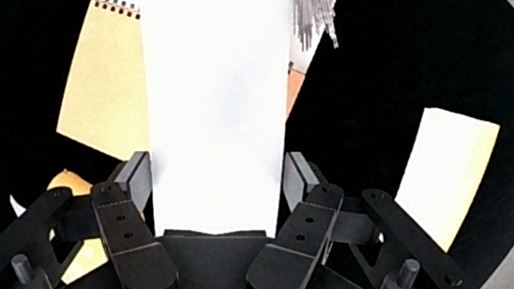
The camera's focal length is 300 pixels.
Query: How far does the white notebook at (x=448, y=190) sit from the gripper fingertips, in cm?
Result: 34.5 centimetres
